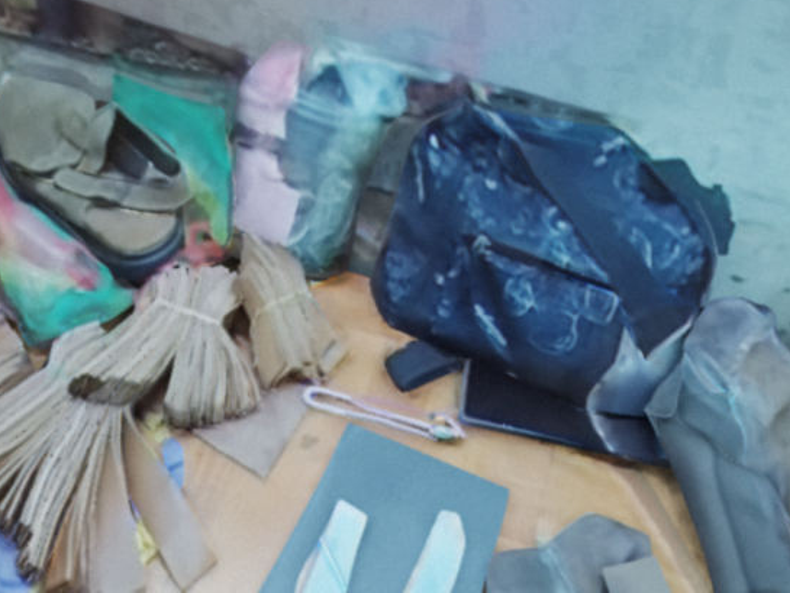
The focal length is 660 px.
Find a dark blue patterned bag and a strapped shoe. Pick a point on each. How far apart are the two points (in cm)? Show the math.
Dark blue patterned bag: at (506, 212), depth ≈ 56.0 cm
Strapped shoe: at (116, 250), depth ≈ 62.6 cm
Gap across the image ≈ 35.4 cm
Depth gap = 62.6 - 56.0 = 6.6 cm
Total distance = sqrt(gap across the image^2 + depth gap^2) = sqrt(35.4^2 + 6.6^2) = 36.0 cm
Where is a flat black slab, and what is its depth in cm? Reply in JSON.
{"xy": [529, 411], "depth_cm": 55.2}
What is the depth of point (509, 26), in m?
0.61
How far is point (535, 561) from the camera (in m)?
0.47
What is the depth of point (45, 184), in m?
0.67
